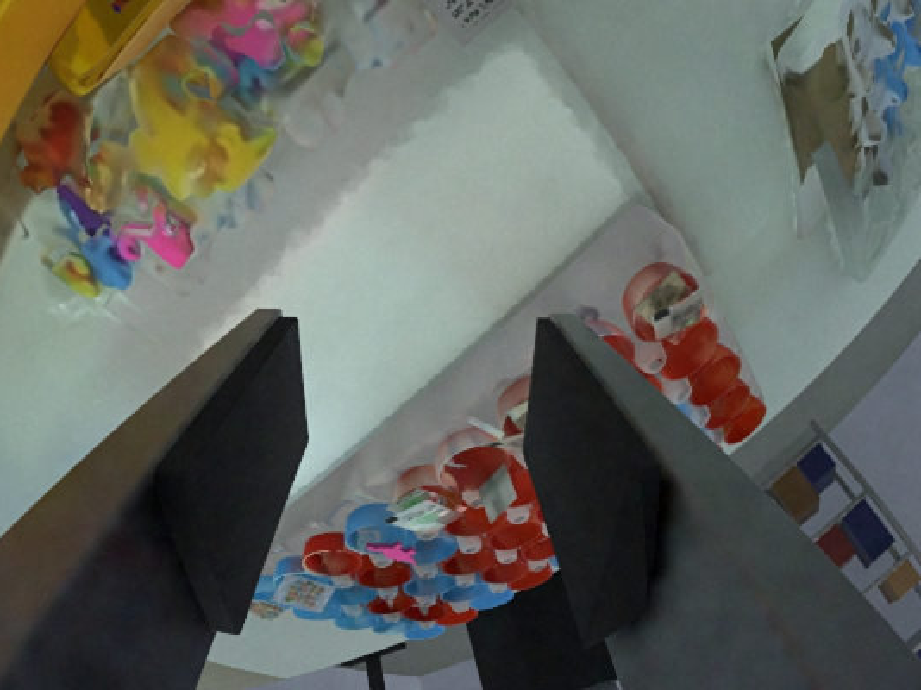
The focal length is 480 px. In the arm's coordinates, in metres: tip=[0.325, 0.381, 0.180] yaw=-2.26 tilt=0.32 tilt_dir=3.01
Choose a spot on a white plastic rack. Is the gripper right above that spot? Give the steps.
White plastic rack: pixel (875, 28)
Where the gripper would land: (370, 193)
Error right in the picture ≈ 0.222 m
Error up in the picture ≈ 0.094 m
Picture right, in the arm's axes = (cos(yaw), sin(yaw)) = (cos(-2.26), sin(-2.26)) = (-0.636, -0.772)
Picture up, in the arm's axes = (-sin(yaw), cos(yaw)) = (0.772, -0.636)
Move = error right × picture right + error up × picture up = 0.222 × (-0.636, -0.772) + 0.094 × (0.772, -0.636) = (-0.069, -0.231) m
New position = tip + move = (0.325, 0.381) + (-0.069, -0.231) = (0.256, 0.150) m
Length of the move = √((-0.069)² + (-0.231)²) = 0.241 m
Lined up (within 0.02 m)? 0.241 ≥ 0.02, so no
